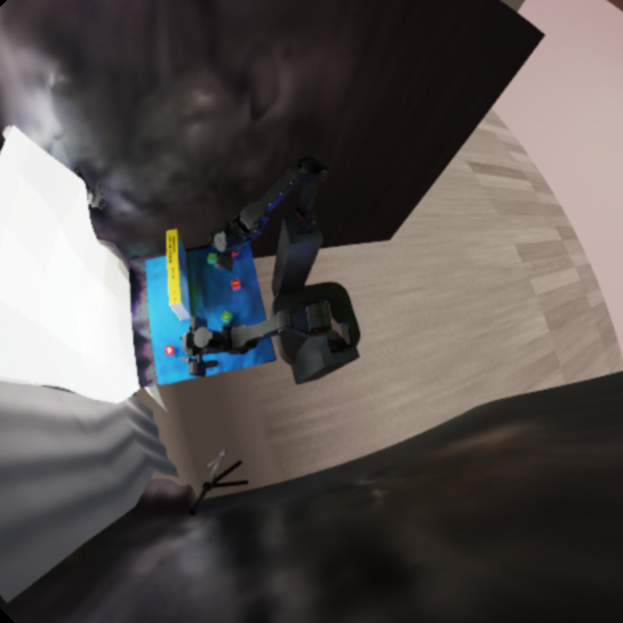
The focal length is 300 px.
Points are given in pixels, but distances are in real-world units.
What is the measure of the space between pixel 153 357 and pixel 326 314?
64.6cm

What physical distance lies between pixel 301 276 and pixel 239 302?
0.531 meters

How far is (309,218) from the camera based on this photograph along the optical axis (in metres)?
1.097

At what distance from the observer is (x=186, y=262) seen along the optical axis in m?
1.087

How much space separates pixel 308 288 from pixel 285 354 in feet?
1.304

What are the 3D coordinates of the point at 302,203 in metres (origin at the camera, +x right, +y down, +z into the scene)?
(-0.032, -0.385, 1.042)

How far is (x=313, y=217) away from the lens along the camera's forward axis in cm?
111.3

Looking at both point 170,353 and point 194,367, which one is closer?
point 194,367

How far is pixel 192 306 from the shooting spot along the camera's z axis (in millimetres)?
1038

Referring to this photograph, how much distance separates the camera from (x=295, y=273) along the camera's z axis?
148.7 centimetres

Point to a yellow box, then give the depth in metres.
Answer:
[174, 293], 0.872 metres

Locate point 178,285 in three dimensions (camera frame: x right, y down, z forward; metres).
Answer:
(-0.413, -0.079, 0.882)

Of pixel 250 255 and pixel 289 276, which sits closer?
pixel 250 255

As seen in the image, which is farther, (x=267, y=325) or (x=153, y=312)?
(x=153, y=312)

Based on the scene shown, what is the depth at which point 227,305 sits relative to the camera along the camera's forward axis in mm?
1065

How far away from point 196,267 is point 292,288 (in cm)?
66.9

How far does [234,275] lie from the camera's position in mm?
1107

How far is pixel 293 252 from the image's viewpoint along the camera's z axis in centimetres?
127.1
